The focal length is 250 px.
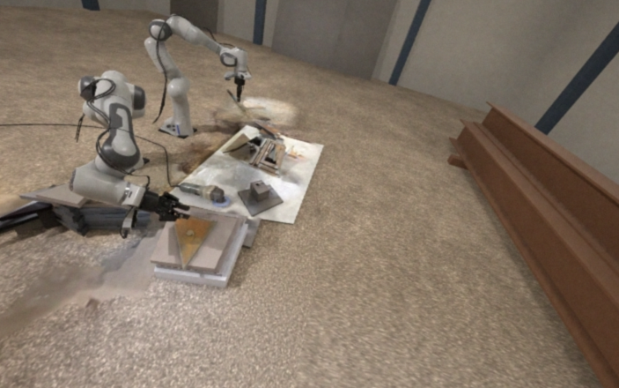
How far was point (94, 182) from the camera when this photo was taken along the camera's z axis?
0.767 meters

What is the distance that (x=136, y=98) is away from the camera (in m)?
1.043

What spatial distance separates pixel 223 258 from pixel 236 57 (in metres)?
1.335

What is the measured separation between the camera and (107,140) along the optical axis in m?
0.773

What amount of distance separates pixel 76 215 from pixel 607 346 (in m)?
2.328

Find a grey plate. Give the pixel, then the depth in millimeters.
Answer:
(204, 257), 1008 millimeters

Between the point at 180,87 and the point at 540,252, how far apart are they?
2.489 m

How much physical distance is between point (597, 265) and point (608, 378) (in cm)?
47.7

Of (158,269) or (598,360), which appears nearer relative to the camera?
(158,269)

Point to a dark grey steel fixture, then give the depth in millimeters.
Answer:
(262, 193), 1444 millimeters

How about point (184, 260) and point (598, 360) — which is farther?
point (598, 360)

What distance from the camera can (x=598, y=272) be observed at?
1.151 m

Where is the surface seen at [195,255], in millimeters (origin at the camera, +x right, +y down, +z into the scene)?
(-454, 243, 1005)

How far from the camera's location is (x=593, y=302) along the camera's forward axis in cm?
117.4

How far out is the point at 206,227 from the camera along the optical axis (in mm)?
1099

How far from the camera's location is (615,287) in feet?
3.566

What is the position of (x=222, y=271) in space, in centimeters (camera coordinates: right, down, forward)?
(-35.5, 31.1, 102.1)

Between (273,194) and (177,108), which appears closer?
(273,194)

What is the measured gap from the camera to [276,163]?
1.757 meters
